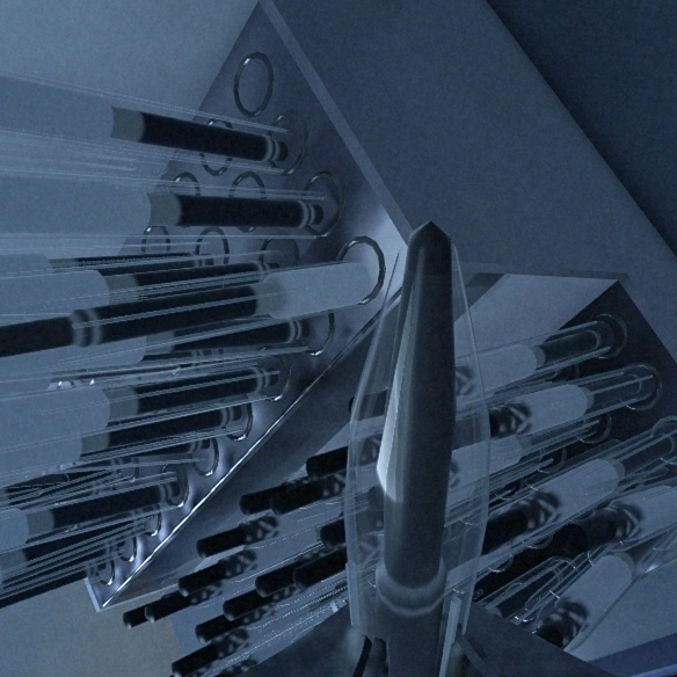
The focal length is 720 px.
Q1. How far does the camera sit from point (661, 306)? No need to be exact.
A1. 21 cm

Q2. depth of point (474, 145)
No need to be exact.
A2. 19 cm

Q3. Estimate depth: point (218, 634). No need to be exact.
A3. 21 cm

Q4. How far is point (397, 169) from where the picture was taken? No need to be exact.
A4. 16 cm

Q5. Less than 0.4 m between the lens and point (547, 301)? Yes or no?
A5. yes

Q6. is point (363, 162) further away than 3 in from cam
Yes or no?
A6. yes

